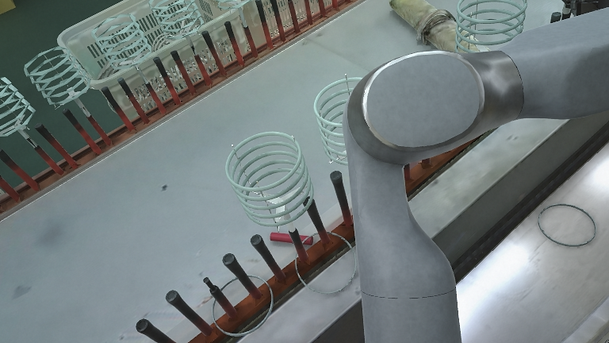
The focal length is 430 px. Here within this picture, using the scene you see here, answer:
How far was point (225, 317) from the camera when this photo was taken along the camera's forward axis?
0.743 m

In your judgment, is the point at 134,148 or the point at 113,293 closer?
the point at 113,293

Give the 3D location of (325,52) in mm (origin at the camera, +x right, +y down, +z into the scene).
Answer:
(61, -344, 1253)

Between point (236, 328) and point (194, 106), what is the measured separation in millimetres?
676

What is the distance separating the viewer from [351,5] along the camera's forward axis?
1383mm

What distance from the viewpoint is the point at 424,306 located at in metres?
0.363

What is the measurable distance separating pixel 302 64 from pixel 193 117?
13.48 inches

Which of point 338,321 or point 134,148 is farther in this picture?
point 134,148

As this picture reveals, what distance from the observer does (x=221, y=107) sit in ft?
3.887

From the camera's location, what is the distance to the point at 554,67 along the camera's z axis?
0.377 meters

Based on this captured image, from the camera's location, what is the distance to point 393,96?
0.351 m

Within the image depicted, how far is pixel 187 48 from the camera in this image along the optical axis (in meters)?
1.284

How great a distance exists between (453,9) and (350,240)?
0.817m

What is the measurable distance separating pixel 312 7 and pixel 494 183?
41.16 inches

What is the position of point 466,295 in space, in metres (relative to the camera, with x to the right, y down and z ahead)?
(0.335, 0.256, 0.892)

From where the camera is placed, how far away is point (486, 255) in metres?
0.943

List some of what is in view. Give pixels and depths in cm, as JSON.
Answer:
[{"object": "coil", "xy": [475, 32], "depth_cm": 71.7}, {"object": "red peg rack", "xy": [242, 310], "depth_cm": 74.6}]

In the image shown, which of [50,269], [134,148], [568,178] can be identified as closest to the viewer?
[50,269]
